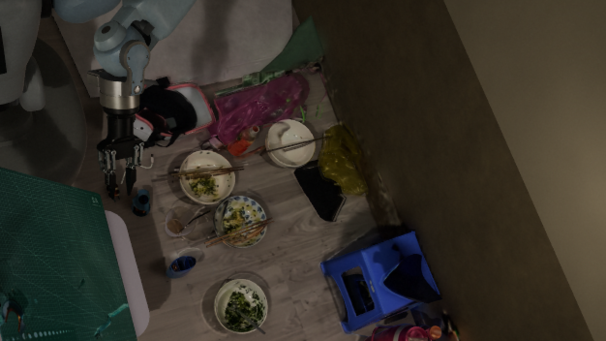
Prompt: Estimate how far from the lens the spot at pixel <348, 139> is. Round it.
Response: 2.6 m

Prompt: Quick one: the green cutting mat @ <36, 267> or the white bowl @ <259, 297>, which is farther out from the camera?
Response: the white bowl

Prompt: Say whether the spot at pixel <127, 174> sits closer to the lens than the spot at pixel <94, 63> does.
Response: yes

